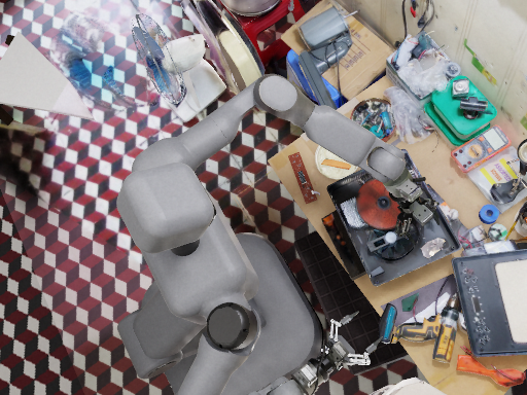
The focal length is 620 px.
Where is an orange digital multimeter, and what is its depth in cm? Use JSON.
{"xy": [477, 153], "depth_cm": 189.0}
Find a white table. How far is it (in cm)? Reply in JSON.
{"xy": [18, 86], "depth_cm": 272.5}
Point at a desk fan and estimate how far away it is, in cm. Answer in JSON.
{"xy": [173, 68], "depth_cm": 249.4}
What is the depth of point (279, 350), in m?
2.24
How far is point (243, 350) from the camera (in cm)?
139.4
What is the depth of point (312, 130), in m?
1.57
